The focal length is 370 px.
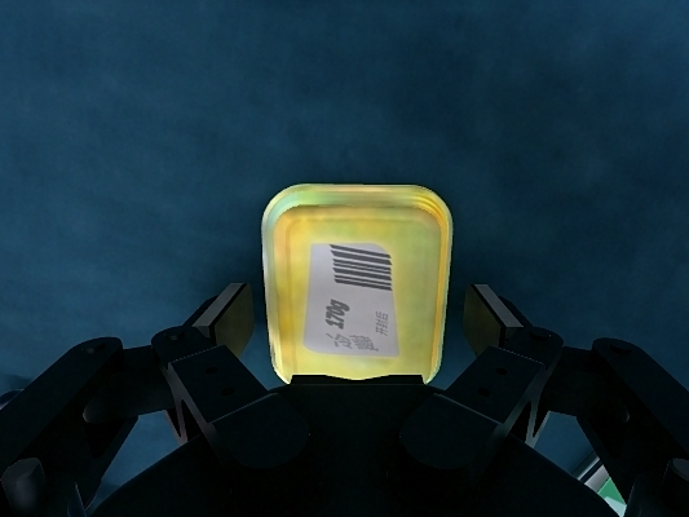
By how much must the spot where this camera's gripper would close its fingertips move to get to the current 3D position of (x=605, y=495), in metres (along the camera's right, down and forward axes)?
(0.113, 0.091, 0.009)

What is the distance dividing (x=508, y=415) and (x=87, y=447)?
3.53 inches

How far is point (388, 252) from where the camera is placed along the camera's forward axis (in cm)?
13.0

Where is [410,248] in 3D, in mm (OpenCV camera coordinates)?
(24, -3, 130)

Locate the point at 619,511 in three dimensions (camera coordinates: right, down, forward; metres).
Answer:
(0.128, 0.118, 0.165)

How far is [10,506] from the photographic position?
0.208ft

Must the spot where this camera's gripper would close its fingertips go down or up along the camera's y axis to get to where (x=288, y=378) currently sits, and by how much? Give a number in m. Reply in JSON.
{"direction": "down", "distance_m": 0.031}

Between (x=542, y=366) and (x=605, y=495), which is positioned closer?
(x=542, y=366)

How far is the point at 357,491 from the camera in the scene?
58mm

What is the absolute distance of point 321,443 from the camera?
67mm

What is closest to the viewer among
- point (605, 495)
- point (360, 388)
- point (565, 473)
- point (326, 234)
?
point (565, 473)

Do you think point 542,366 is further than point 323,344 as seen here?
No

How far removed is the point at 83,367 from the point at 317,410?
58 millimetres

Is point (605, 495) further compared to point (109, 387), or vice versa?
point (605, 495)

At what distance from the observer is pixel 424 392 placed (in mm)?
80

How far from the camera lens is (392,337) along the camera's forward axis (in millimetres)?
141

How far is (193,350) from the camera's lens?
0.097 metres

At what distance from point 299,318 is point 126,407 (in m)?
0.059

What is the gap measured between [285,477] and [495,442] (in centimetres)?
3.5

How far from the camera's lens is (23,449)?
0.068 metres

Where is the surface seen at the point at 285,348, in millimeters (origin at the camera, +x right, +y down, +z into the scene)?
(-23, 35, 144)

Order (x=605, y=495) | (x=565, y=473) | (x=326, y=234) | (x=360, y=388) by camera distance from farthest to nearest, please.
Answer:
(x=605, y=495) → (x=326, y=234) → (x=360, y=388) → (x=565, y=473)

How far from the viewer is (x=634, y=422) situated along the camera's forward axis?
7.6cm

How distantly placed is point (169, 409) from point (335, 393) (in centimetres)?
5.4

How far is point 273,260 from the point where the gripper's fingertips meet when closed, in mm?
40

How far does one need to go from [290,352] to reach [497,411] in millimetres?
93

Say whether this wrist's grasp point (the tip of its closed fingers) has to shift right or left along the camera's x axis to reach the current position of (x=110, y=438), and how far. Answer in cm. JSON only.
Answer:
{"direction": "left", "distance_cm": 6.4}
